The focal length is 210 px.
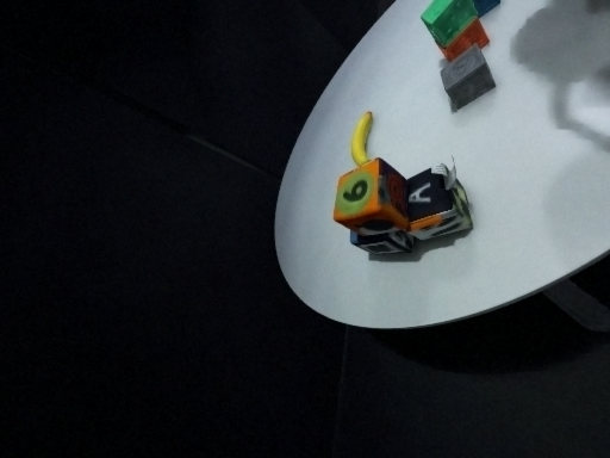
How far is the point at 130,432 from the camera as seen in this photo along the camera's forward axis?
69.3 cm

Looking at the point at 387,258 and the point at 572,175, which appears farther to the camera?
the point at 387,258

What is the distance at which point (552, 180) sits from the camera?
0.25 m

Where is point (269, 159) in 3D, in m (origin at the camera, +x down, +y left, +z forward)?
(-0.389, 0.196, 1.179)

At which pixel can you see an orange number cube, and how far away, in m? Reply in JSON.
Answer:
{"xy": [368, 210], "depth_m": 0.257}

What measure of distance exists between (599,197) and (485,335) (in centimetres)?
81.4

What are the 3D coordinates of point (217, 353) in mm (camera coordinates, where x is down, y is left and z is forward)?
(516, 363, 875)

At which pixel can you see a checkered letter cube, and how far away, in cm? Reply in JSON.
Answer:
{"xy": [427, 216], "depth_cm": 27.7}

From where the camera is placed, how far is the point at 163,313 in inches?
31.27

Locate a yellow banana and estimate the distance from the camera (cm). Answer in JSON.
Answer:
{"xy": [358, 137], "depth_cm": 54.5}

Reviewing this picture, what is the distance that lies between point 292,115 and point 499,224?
4.349ft

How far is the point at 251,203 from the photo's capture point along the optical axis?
1.07 meters

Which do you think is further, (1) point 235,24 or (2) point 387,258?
(1) point 235,24

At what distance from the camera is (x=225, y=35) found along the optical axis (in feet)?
3.79

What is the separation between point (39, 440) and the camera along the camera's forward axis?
1.931 ft

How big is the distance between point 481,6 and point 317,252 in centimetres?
59.0

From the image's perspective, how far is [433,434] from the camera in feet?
2.70

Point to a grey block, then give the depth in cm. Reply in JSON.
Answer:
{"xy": [461, 86], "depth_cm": 34.4}

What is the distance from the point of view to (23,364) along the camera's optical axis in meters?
0.59

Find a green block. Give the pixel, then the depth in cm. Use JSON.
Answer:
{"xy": [449, 16], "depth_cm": 34.6}

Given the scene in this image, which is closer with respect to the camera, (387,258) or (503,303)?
(503,303)

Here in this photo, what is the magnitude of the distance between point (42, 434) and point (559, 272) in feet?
3.92
